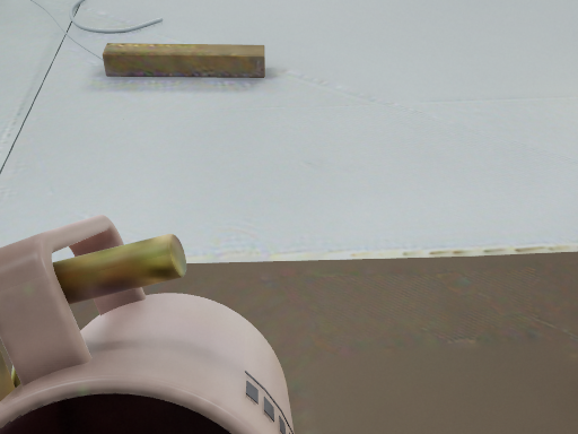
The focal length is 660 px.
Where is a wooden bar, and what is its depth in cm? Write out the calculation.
Position in the image: (161, 57)
Edge pixels: (102, 59), (265, 61)
Apparent size = sqrt((265 - 102)^2 + (61 - 59)^2) = 163 px
True size ≈ 17.6 cm
Distance from the camera = focal length * true size / apparent size = 660 * 17.6 / 163 = 71.3 cm
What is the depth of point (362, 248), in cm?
52.4
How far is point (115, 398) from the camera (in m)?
0.220
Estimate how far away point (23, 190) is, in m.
0.567
